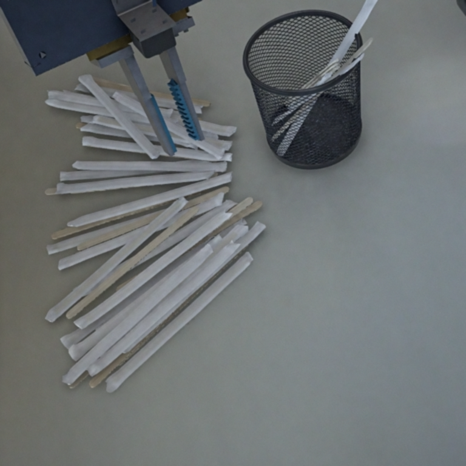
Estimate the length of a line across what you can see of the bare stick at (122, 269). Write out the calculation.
Actual size: about 14.0 cm
Edge pixels: (67, 317), (198, 206)
Size in the image = sqrt((198 - 67)^2 + (317 - 206)^2) = 172 px
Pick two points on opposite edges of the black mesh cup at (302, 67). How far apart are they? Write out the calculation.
Actual size: about 12.8 cm
Edge pixels: (291, 12), (322, 168)
Size in the image = sqrt((322 - 291)^2 + (168 - 12)^2) = 159 px
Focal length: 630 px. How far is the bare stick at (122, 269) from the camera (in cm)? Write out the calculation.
Distance from the camera = focal length * actual size / size in the image = 630 * 14.0 / 172 = 51.3 cm
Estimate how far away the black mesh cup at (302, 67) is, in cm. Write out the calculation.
Distance from the camera = focal length * actual size / size in the image = 630 * 12.8 / 159 = 50.7 cm
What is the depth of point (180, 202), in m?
0.541
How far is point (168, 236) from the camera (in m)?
0.527
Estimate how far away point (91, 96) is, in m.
0.643
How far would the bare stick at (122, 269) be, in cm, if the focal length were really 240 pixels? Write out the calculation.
Distance from the camera = focal length * actual size / size in the image = 240 * 14.0 / 172 = 19.5 cm
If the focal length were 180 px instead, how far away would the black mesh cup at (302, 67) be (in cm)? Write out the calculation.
Distance from the camera = focal length * actual size / size in the image = 180 * 12.8 / 159 = 14.5 cm
